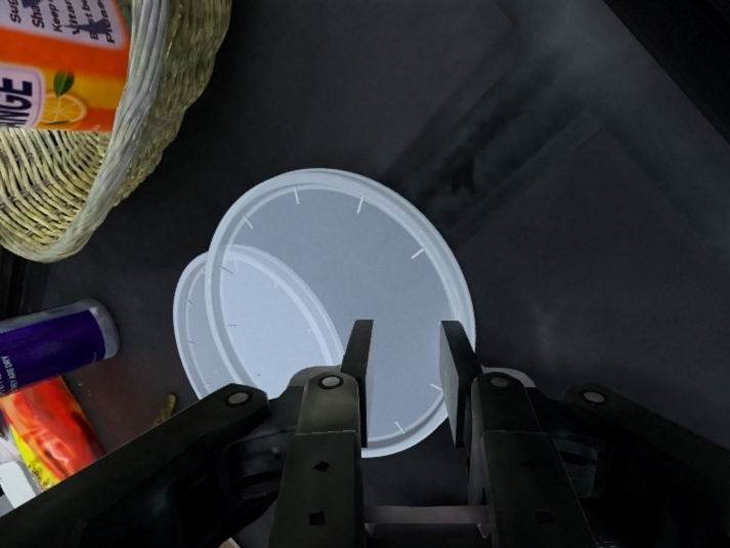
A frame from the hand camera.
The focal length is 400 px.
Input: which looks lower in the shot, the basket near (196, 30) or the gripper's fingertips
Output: the gripper's fingertips
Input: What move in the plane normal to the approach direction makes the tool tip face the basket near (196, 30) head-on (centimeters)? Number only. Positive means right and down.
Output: -6.7, -9.9
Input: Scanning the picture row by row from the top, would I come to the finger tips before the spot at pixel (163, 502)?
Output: yes
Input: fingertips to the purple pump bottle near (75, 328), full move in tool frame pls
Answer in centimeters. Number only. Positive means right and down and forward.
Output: -21.5, 4.5, 12.0
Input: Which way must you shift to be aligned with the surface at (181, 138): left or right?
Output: left
